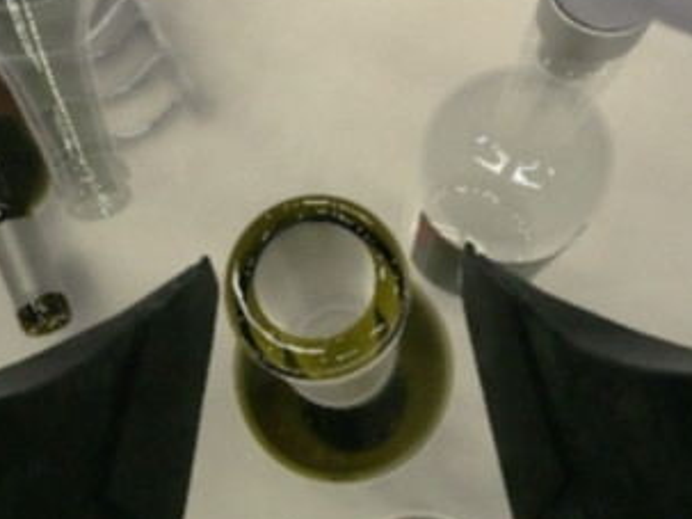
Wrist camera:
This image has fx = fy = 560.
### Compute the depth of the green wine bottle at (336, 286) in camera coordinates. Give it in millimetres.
The depth is 131 millimetres.

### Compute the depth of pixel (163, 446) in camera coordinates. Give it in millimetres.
The depth is 113 millimetres.

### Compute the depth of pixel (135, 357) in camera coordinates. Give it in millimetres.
The depth is 101 millimetres.

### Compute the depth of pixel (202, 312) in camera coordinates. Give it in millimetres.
The depth is 141 millimetres.

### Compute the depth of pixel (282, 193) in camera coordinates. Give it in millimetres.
The depth is 404 millimetres.

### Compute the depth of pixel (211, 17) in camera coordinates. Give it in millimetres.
The depth is 451 millimetres.

